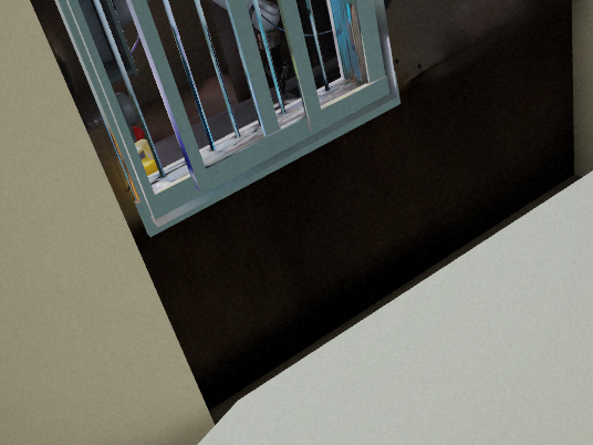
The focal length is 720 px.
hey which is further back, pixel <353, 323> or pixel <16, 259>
pixel <353, 323>
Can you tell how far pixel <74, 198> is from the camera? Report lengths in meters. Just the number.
1.79
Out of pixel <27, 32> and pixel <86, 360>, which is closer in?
pixel <27, 32>
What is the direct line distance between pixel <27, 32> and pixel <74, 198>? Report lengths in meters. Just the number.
0.42
